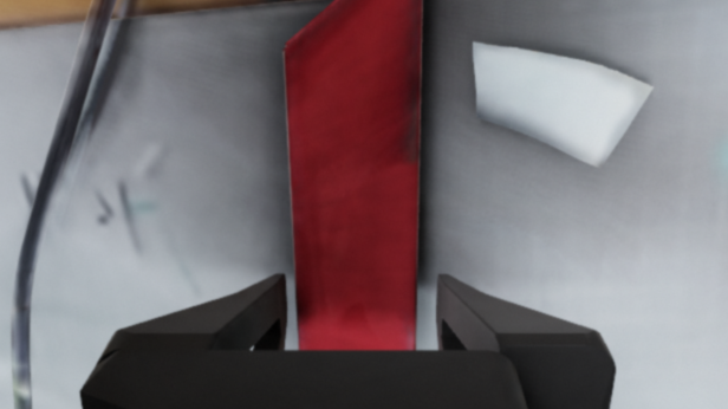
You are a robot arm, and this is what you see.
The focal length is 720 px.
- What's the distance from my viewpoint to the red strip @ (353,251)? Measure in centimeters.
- 19.1 cm
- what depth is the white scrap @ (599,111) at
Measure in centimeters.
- 18.2 cm
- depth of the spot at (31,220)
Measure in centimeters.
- 20.8 cm
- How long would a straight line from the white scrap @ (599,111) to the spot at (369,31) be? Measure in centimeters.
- 6.2 cm
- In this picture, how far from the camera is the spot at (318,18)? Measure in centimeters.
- 17.3 cm
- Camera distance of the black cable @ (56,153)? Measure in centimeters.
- 19.8 cm
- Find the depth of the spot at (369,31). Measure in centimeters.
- 16.9 cm
